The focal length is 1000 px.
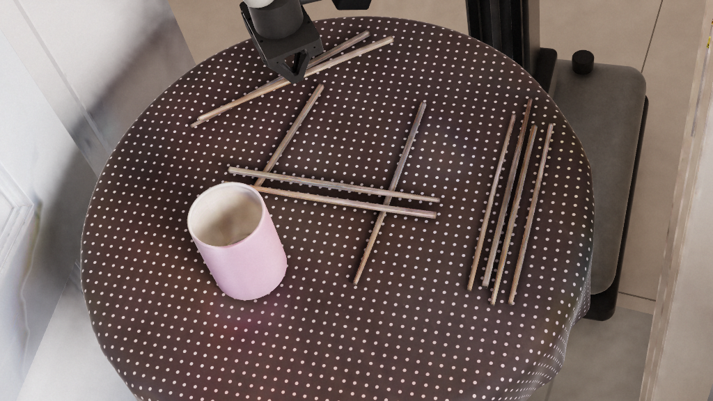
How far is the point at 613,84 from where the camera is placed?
1832 millimetres

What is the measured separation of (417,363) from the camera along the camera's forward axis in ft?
3.351

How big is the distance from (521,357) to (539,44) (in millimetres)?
880

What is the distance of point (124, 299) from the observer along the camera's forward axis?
112.2 cm

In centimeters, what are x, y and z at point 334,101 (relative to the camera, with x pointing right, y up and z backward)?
(-2.7, 12.2, -123.7)

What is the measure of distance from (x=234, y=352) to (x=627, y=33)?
1.407 m

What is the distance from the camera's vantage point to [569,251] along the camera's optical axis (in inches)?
41.94

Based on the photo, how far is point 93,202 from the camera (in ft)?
3.967

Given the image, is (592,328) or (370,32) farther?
(592,328)

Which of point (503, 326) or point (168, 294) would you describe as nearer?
point (503, 326)

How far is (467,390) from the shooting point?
0.996 meters

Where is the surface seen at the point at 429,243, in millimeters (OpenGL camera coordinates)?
(80, -47, -1100)

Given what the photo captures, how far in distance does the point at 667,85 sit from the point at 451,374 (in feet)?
4.123

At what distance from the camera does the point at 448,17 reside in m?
2.271

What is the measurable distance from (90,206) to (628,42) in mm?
1343

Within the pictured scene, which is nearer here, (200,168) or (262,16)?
(262,16)

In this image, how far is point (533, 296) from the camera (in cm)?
104.2

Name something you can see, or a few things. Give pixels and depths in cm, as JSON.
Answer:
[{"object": "pink cup", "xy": [252, 237], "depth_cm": 101.3}, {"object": "wooden chopstick", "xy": [386, 40], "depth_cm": 123.0}]
